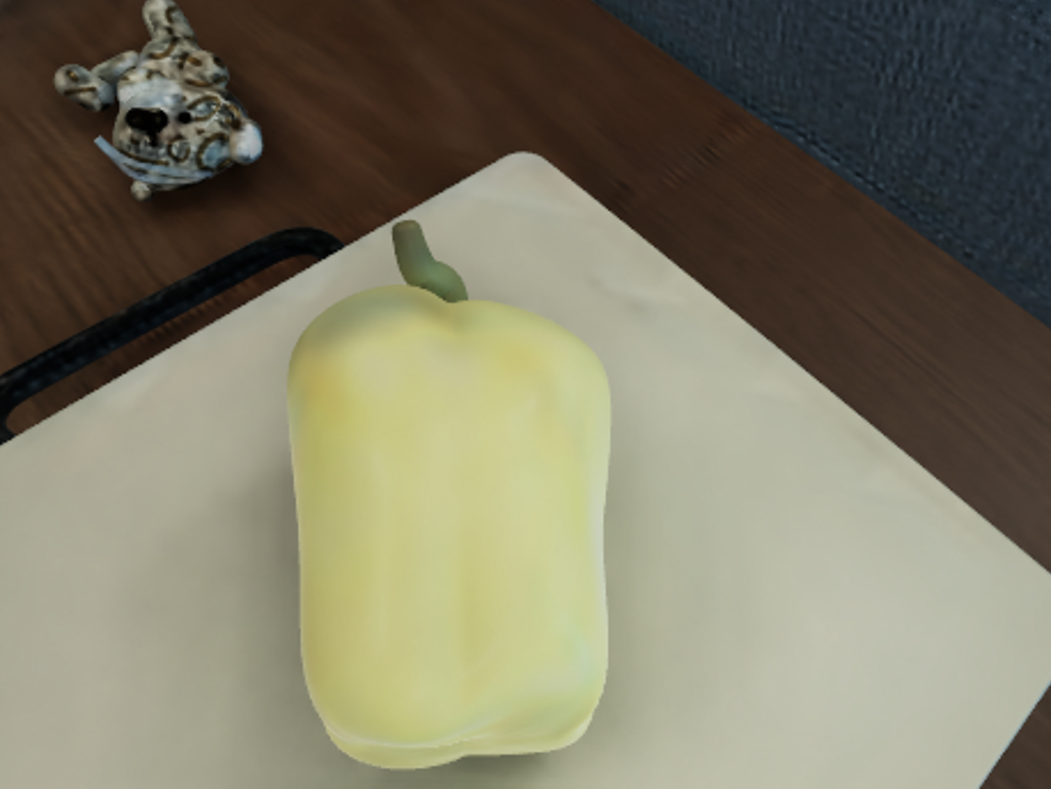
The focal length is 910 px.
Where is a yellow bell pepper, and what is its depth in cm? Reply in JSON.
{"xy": [405, 503], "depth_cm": 10.8}
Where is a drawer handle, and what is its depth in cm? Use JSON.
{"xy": [223, 274], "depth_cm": 25.5}
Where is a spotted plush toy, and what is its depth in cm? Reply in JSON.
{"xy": [157, 83], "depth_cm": 30.1}
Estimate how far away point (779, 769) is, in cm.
13.7
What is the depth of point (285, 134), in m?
0.339
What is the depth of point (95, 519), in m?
0.147
